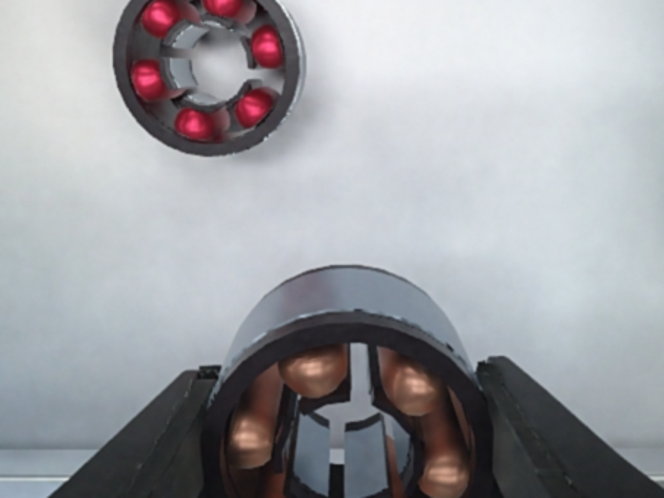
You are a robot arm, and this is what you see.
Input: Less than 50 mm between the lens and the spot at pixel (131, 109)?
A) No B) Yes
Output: A
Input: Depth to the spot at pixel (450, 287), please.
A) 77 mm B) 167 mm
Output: B
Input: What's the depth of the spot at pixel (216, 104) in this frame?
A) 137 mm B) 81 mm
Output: A
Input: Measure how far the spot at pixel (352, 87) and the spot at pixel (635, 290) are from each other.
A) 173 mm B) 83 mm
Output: B
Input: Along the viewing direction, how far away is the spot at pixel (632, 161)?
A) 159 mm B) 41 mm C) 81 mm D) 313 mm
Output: A
